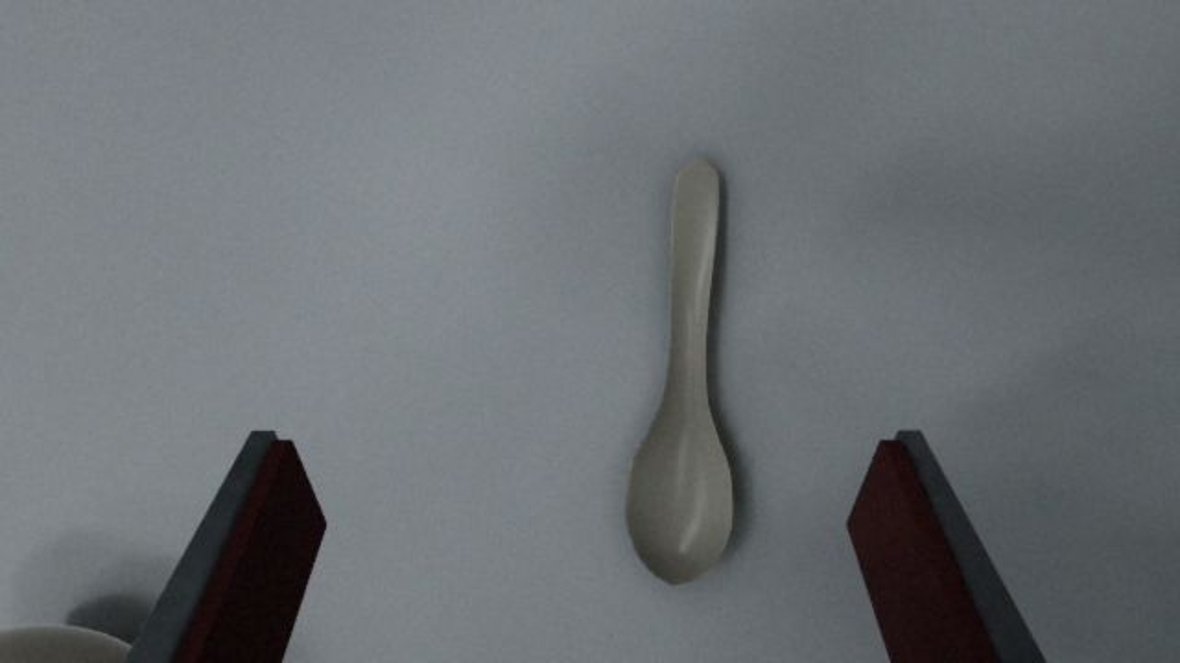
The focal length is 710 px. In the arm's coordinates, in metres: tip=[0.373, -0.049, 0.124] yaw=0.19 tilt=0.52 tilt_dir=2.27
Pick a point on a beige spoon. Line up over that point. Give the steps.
Beige spoon: at (666, 501)
Where the gripper would land: (685, 317)
Offset right in the picture ≈ -0.005 m
Offset up in the picture ≈ -0.067 m
Picture right, in the arm's axes = (cos(yaw), sin(yaw)) = (cos(0.19), sin(0.19)) = (0.982, 0.189)
Picture up, in the arm's axes = (-sin(yaw), cos(yaw)) = (-0.189, 0.982)
Move = offset right × picture right + offset up × picture up = -0.005 × (0.982, 0.189) + (-0.067) × (-0.189, 0.982) = (0.008, -0.067) m
Target = tip + move = (0.373, -0.049) + (0.008, -0.067) = (0.381, -0.116) m
Distance to move = √(0.008² + (-0.067)²) = 0.067 m
Already lined up (within 0.02 m)? 0.067 ≥ 0.02, so no
